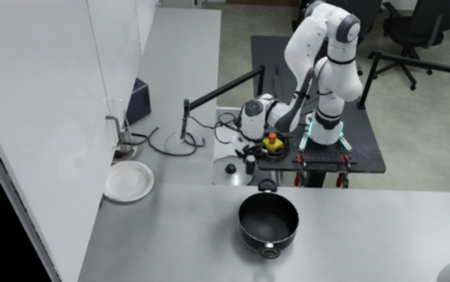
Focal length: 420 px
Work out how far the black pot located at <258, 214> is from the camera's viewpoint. 1.80 meters
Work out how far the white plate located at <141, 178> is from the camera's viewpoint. 1.92 meters
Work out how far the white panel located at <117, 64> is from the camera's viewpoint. 1.35 meters
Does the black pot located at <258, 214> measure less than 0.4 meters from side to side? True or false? true
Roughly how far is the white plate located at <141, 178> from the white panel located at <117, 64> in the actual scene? 0.71 meters
